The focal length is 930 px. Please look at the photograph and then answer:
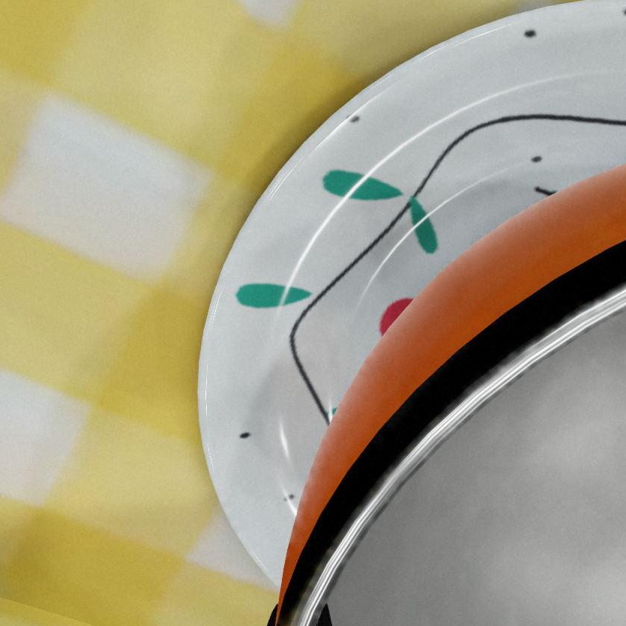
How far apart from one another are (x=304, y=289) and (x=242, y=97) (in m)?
0.03

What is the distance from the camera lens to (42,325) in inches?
6.75

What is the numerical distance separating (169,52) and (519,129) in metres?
0.06

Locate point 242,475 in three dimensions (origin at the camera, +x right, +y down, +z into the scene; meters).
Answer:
(-0.013, 0.030, 0.173)

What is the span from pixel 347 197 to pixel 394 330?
52mm

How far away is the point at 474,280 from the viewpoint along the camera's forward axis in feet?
0.30

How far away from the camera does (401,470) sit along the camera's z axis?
0.08 m

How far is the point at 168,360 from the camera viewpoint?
17.6 cm

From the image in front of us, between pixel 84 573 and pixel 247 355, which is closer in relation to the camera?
pixel 247 355

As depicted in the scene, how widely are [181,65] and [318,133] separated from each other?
1.04 inches

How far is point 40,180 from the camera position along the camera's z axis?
0.16 meters

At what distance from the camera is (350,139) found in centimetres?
14.6

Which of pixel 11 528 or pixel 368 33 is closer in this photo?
pixel 368 33

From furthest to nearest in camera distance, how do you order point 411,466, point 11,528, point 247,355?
1. point 11,528
2. point 247,355
3. point 411,466

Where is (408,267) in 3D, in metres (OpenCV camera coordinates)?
(0.017, -0.008, 0.165)

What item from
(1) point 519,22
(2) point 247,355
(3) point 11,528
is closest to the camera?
(1) point 519,22

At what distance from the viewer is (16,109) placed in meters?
0.15

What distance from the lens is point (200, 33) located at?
15.1 centimetres

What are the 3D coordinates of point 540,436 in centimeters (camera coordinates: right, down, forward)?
(3.8, 2.0, 15.2)

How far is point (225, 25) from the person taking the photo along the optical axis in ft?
0.49

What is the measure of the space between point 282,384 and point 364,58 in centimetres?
5.9

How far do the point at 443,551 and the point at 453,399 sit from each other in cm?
7.6

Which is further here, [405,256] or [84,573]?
[84,573]
